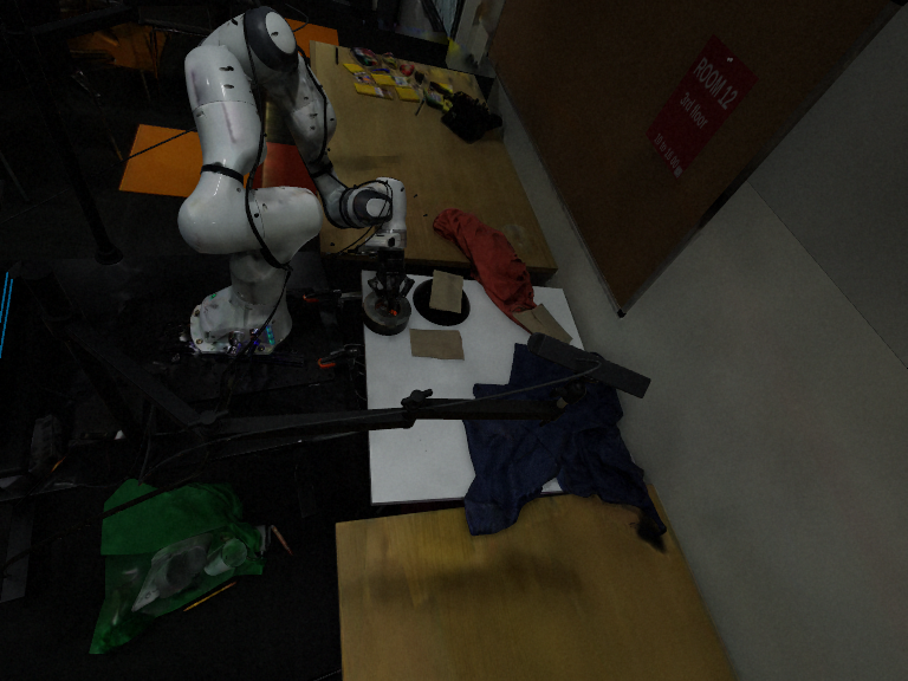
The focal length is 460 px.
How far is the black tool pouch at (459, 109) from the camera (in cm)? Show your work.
Physical size: about 23.5 cm
Endpoints: (445, 98), (486, 131)
Apparent size = sqrt((486 - 445)^2 + (131 - 98)^2) = 53 px
Distance from the camera = focal length * physical size / apparent size = 460 * 23.5 / 53 = 204.0 cm
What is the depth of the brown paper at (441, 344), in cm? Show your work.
Physical size: about 16.6 cm
Endpoints: (410, 343), (462, 345)
Apparent size = sqrt((462 - 410)^2 + (345 - 343)^2) = 52 px
Distance from the camera = focal length * physical size / apparent size = 460 * 16.6 / 52 = 146.8 cm
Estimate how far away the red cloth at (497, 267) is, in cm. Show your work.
Physical size: about 48.5 cm
Endpoints: (450, 208), (530, 309)
Apparent size = sqrt((530 - 450)^2 + (309 - 208)^2) = 129 px
Distance from the camera = focal length * physical size / apparent size = 460 * 48.5 / 129 = 172.9 cm
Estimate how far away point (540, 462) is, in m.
1.235
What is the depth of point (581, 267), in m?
1.689
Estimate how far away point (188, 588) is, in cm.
147.1
